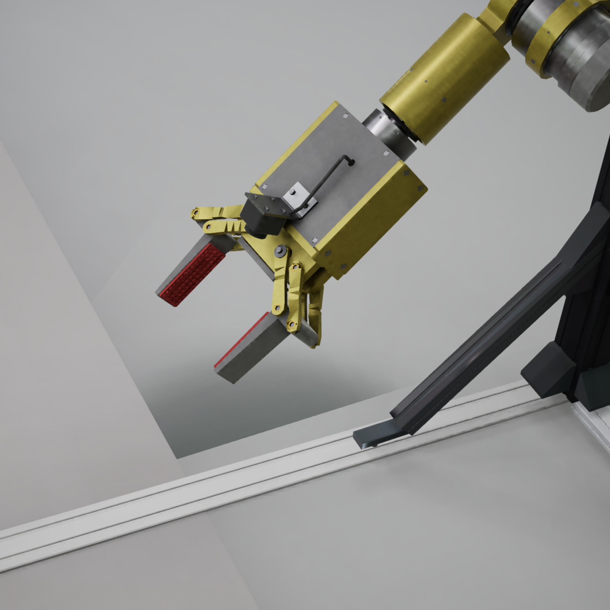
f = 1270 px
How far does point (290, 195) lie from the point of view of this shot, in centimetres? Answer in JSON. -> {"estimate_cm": 92}
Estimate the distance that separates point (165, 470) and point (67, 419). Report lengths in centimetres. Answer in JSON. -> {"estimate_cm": 19}
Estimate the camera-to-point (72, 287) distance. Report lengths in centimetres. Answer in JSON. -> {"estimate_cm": 222}
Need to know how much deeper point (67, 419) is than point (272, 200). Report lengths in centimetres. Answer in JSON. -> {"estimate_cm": 107}
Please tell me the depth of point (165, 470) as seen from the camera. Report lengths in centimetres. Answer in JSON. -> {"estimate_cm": 192}
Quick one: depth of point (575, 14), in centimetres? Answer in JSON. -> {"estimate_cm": 87}
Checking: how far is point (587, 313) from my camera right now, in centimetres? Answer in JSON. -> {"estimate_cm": 196}
